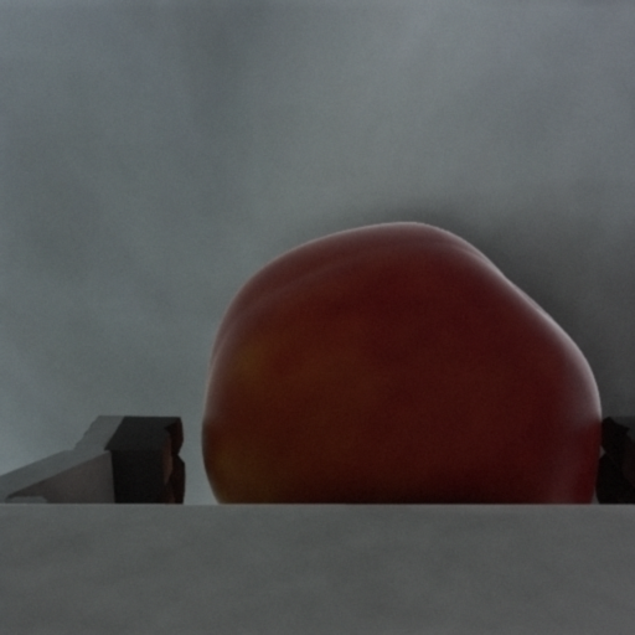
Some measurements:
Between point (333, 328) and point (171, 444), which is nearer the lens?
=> Point (333, 328).
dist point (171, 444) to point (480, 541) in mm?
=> 67 mm.
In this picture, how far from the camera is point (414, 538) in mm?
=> 76 mm.
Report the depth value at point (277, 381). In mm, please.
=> 106 mm.
